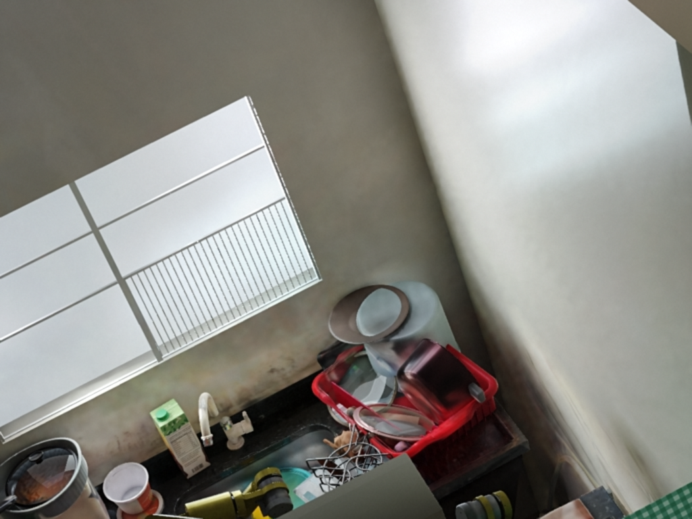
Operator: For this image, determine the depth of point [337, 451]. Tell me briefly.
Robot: Measured from the camera, point [337, 451] is 4.33 metres away.
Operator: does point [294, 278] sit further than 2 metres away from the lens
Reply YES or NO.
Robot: YES.
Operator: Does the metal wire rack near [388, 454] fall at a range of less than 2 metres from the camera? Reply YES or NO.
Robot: NO.
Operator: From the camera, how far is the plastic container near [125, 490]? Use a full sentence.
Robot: Looking through the camera, the plastic container near [125, 490] is about 4.47 metres away.
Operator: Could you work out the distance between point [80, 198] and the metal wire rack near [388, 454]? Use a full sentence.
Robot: Taking depth into account, point [80, 198] and the metal wire rack near [388, 454] are 0.96 metres apart.
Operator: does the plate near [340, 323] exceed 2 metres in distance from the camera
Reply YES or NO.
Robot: YES.
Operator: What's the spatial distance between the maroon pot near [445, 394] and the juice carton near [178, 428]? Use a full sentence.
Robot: The straight-line distance between the maroon pot near [445, 394] and the juice carton near [178, 428] is 0.71 metres.
